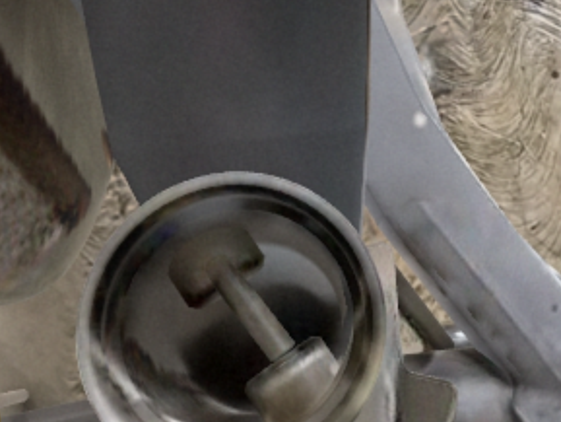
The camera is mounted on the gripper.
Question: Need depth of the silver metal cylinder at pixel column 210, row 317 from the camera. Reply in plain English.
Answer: It's 17.7 cm away.

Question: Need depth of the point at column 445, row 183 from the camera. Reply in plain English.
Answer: It's 22.1 cm away.

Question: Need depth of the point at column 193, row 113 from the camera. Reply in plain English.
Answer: It's 14.8 cm away.

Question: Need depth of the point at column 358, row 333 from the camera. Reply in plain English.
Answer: It's 11.3 cm away.

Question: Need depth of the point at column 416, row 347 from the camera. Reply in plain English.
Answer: It's 25.8 cm away.

